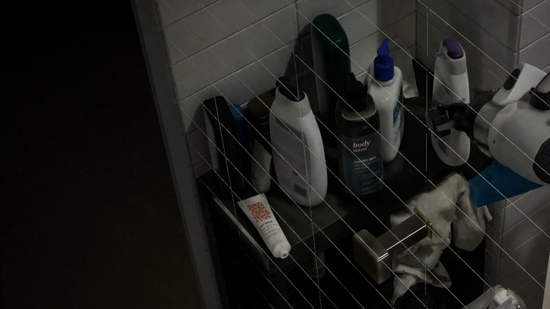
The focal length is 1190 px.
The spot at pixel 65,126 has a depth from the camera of 3.42 meters.
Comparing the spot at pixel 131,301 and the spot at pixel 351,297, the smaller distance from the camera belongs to the spot at pixel 351,297.
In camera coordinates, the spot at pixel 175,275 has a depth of 3.03 meters.
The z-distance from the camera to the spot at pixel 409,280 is 2.08 meters.
